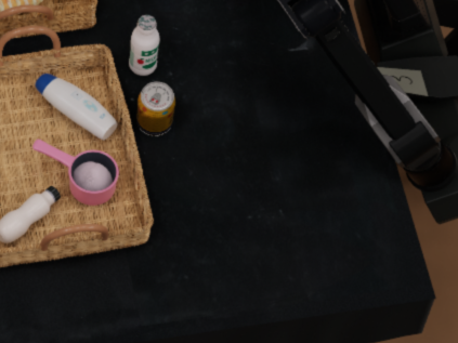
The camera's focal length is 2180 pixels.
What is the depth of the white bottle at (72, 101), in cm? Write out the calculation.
True span ≈ 16.2 cm
Edges: (39, 76), (113, 131)
Apparent span = √((113 - 39)² + (131 - 76)²) = 92 px
Depth = focal length · true span / apparent span = 2180 · 16.2 / 92 = 383.9 cm
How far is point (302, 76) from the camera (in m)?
3.853
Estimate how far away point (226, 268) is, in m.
3.650
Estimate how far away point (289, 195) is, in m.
3.725
